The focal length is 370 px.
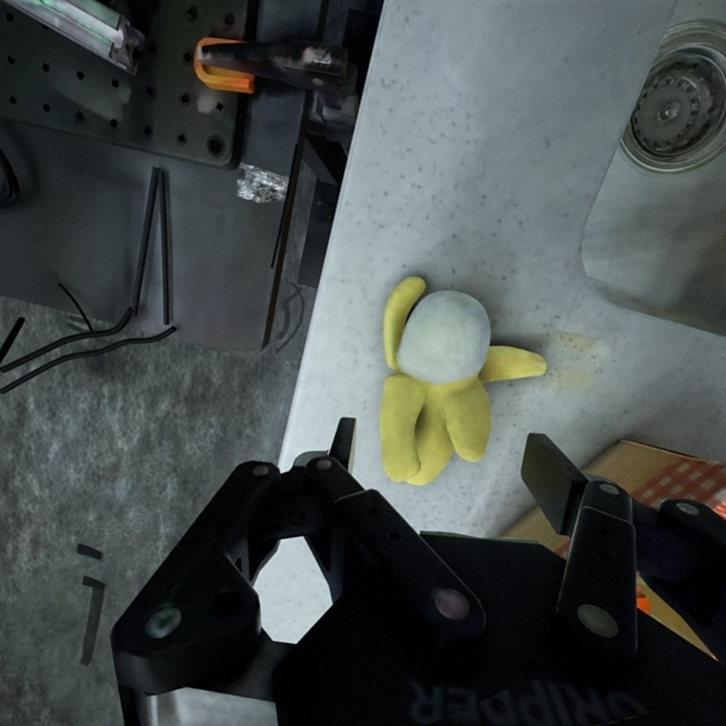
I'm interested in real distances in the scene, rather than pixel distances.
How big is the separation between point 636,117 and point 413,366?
0.36 meters

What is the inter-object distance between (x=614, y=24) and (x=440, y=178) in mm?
114

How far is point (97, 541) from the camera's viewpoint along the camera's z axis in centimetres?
143.3

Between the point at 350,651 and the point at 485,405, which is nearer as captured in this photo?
the point at 350,651

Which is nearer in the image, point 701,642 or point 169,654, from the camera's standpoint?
point 169,654

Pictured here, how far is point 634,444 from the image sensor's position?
23.6 centimetres

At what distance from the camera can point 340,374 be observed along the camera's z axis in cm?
25.9

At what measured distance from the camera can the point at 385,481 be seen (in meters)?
0.28

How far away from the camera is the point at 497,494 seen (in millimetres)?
275

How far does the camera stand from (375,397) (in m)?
0.26

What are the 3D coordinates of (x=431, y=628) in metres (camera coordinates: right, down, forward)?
(0.012, 0.044, 0.062)

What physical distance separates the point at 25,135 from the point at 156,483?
4.305ft

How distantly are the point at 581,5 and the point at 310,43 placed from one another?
5.84 inches

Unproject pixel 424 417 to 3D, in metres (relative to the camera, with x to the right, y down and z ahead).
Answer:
(0.035, 0.031, 0.209)

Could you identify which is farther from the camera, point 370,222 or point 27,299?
point 27,299

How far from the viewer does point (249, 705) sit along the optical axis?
0.199ft

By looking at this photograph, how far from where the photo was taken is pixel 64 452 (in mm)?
1334

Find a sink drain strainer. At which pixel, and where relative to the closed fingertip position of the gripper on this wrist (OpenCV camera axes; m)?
[667,106], offset (0.250, -0.270, 0.175)
